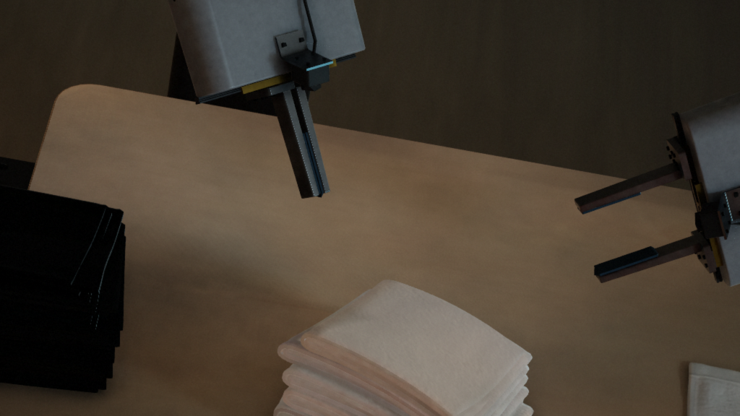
Input: What is the depth value of the folded black towel near (64, 227)?
Output: roughly 2.50m
Input: What is the depth value of the folded white towel near (462, 355)?
Output: roughly 2.48m
Input: What is the depth value of the surface at (102, 360)?
Output: roughly 2.47m
